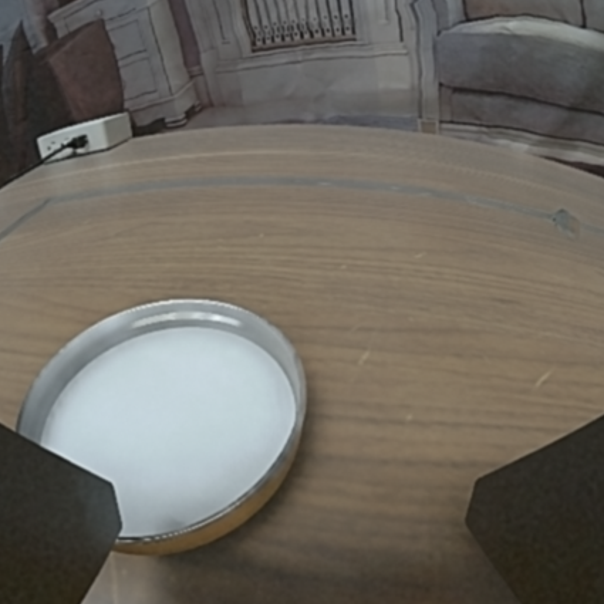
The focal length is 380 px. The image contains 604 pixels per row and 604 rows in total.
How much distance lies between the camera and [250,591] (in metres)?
0.07

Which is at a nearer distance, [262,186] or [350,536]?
[350,536]

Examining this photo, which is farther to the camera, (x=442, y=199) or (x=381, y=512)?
(x=442, y=199)

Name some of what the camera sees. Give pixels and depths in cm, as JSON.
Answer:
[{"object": "white power strip", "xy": [74, 139], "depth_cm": 45.3}, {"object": "white jar lid", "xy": [115, 391], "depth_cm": 11.3}]

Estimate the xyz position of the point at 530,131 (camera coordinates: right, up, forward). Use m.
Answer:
(0.318, 0.253, 0.440)

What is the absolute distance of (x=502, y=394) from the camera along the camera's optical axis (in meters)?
0.11

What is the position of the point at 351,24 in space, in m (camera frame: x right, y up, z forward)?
(0.070, 0.368, 0.413)

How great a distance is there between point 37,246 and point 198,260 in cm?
14.0

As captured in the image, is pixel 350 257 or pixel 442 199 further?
pixel 442 199

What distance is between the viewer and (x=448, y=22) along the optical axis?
0.38 metres

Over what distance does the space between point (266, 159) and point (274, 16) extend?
0.26 m

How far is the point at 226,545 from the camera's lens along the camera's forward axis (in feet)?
0.25

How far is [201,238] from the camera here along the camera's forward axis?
0.20 meters

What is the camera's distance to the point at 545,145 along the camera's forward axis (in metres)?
0.44

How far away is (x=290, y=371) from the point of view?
0.11 meters

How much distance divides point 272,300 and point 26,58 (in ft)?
2.30

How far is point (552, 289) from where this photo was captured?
0.554 ft

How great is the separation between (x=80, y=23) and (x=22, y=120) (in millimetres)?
225
